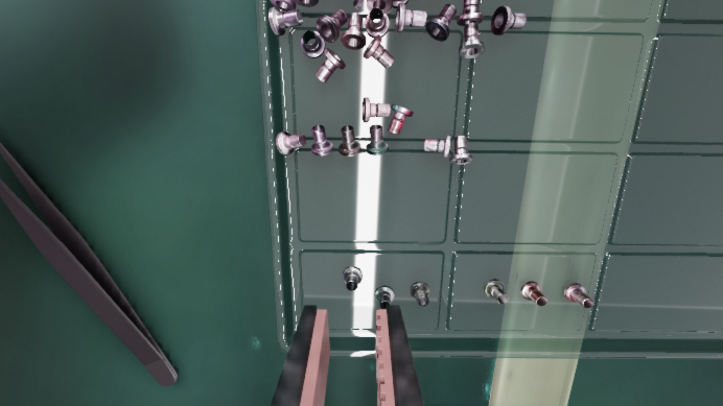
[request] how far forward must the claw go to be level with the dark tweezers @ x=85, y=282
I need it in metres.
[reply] Roughly 0.040 m.
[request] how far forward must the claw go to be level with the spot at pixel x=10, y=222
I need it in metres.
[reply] Roughly 0.054 m.
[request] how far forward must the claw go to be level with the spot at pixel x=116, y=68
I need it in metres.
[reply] Roughly 0.068 m.
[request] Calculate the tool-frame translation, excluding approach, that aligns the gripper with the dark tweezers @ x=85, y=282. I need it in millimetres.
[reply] It's 120 mm to the left and 11 mm down.
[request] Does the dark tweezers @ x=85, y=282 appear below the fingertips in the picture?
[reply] No.
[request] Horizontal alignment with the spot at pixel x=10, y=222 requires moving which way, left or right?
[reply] Should be left.
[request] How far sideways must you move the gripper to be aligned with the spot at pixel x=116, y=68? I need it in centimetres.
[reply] I'd say 9.6 cm to the left.
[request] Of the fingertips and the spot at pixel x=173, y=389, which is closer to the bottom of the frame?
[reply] The spot at pixel x=173, y=389 is closer to the bottom edge than the fingertips.
